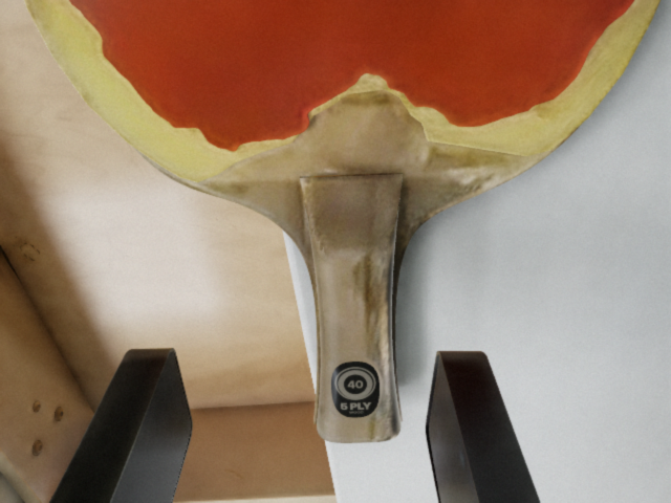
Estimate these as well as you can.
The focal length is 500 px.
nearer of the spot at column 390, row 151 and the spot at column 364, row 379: spot at column 390, row 151
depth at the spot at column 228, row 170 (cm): 13.6
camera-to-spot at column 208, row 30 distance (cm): 11.6
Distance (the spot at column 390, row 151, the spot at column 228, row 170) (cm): 4.5
